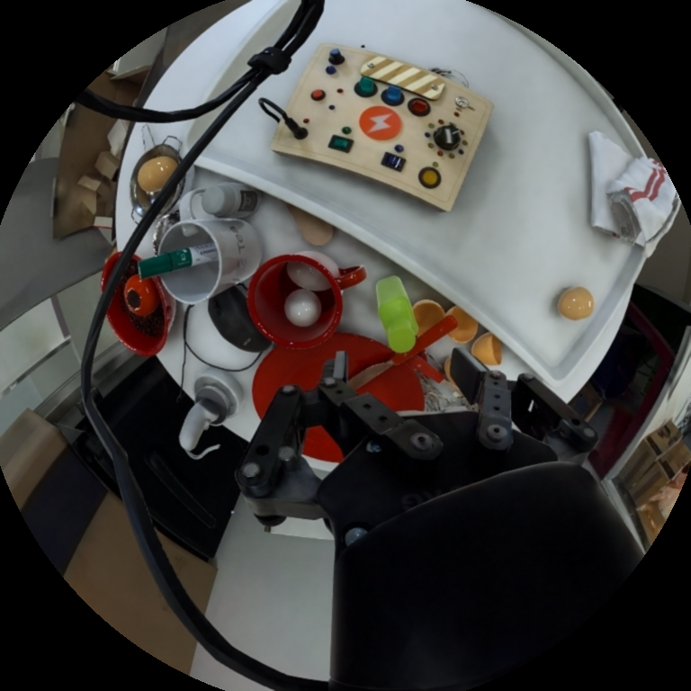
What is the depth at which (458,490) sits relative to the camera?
0.036 meters

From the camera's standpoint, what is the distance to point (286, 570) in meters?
0.616

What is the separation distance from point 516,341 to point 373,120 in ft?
1.011

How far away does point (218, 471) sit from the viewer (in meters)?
0.746

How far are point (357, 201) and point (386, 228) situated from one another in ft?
0.140

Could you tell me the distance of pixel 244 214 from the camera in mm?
240

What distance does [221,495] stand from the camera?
73.2 centimetres

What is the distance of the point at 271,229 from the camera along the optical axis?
10.50 inches

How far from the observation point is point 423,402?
0.338 m

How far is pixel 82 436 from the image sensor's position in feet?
0.956

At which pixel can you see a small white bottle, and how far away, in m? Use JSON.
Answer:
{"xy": [231, 193], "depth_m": 0.195}

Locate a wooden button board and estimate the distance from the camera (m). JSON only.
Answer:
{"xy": [425, 120], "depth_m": 0.167}

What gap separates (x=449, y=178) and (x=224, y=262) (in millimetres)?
228

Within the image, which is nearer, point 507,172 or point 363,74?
point 363,74

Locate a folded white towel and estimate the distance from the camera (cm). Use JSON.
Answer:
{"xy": [602, 220], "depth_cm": 17.9}

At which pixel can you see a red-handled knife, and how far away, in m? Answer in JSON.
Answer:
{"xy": [441, 325], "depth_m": 0.261}

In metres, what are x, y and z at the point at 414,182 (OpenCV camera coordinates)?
(0.067, -0.158, 0.202)

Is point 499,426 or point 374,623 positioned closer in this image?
point 374,623

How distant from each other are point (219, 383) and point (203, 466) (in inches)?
20.21

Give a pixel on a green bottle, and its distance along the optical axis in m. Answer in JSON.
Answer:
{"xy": [407, 326], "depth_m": 0.192}

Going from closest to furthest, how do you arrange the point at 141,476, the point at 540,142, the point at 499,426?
the point at 499,426 < the point at 540,142 < the point at 141,476

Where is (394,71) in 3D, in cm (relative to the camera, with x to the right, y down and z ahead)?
(4.8, -26.9, 13.8)
